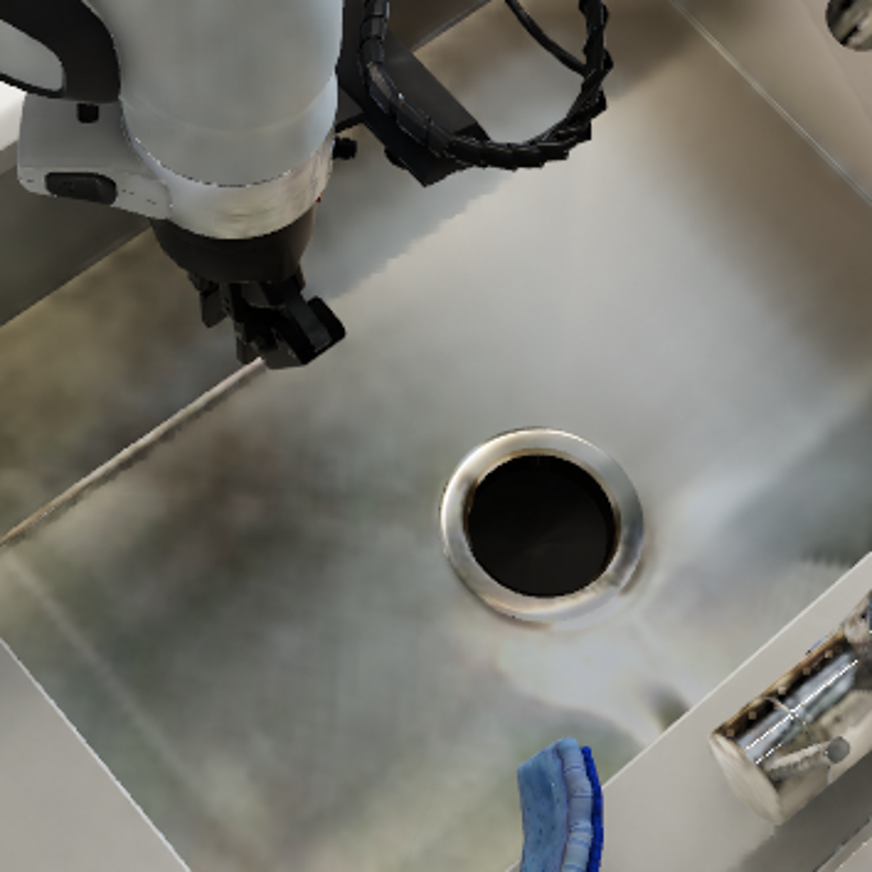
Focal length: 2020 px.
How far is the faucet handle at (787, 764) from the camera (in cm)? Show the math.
Physical span ≈ 4.7 cm
Opposite edges: (735, 712), (817, 794)
Span in pixels = √((817 − 735)² + (794 − 712)²) = 116 px
Distance from the camera = focal length × physical span / span in pixels = 2020 × 4.7 / 116 = 81.8 cm
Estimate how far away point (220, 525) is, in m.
1.079
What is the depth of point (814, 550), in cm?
112.3
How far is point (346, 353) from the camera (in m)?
1.128
